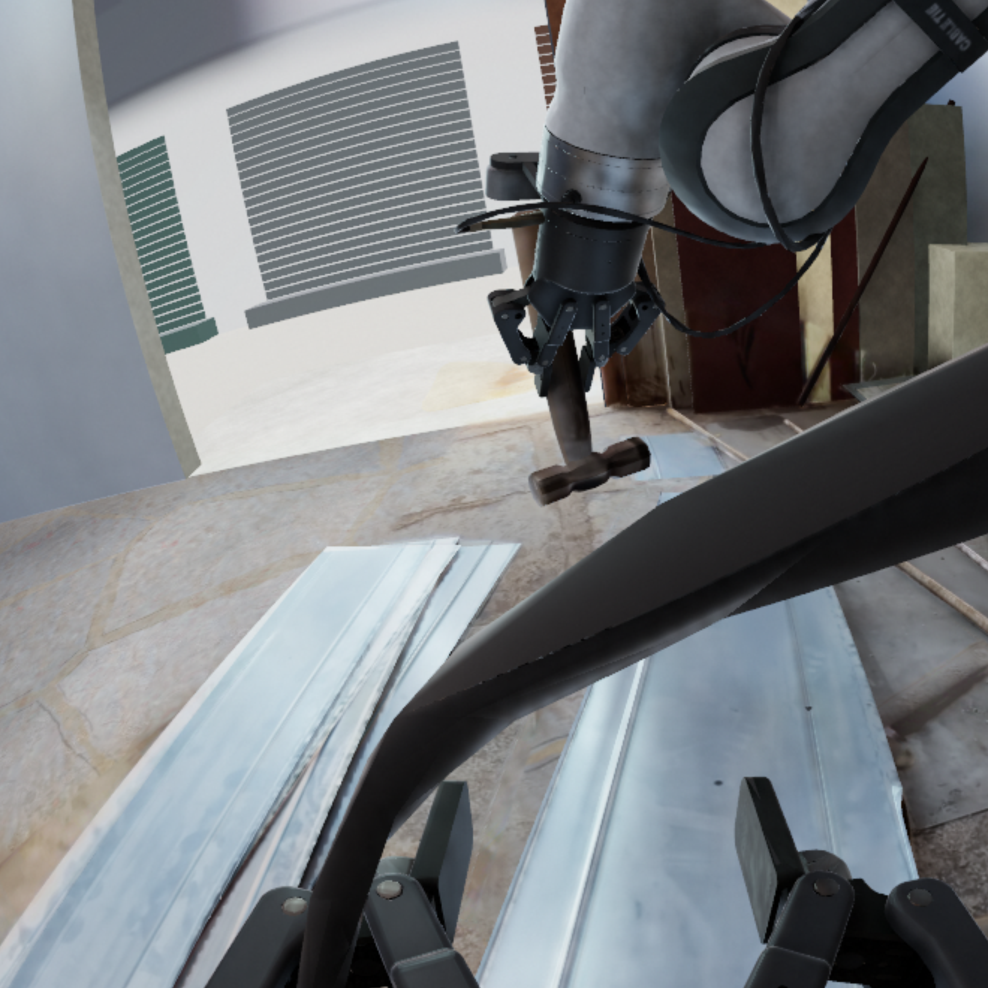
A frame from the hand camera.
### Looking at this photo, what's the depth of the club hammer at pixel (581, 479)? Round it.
approximately 22 inches

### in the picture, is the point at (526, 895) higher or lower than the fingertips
lower

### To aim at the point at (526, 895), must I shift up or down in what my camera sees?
down

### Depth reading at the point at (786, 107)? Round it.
approximately 9 inches

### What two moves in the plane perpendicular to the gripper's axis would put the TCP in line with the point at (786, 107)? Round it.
right: 3 inches, up: 9 inches

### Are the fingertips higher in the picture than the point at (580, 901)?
yes

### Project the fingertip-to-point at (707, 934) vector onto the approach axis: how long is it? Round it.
approximately 4 inches

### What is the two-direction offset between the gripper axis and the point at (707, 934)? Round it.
right: 2 inches, down: 8 inches

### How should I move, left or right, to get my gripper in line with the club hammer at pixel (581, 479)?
left

